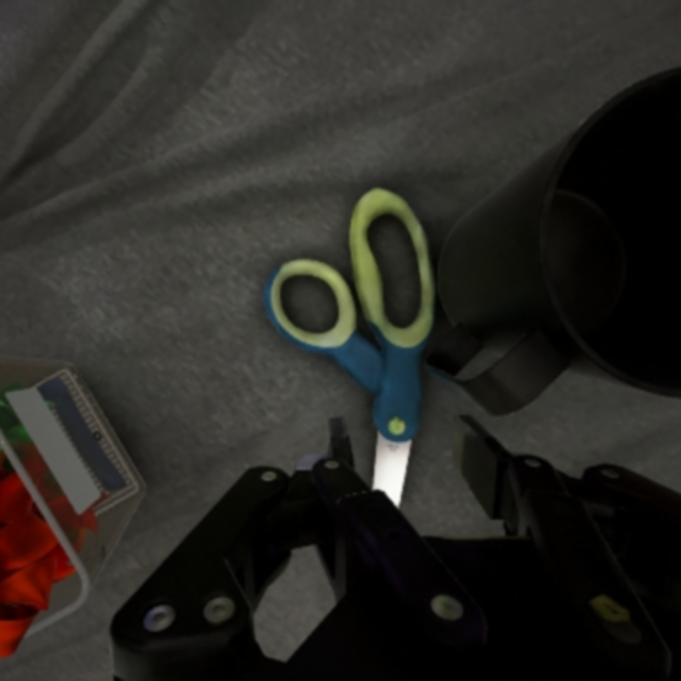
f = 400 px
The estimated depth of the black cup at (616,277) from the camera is 0.170m.
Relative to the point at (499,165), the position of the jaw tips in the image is lower.
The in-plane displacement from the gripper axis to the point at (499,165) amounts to 0.057m to the right and 0.119m up.
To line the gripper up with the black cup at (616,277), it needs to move 0.093m to the right.
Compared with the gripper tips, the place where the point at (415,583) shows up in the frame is lower.
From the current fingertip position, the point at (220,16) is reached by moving 0.081m to the left, 0.188m up and 0.064m forward.
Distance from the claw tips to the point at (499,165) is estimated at 0.145m.
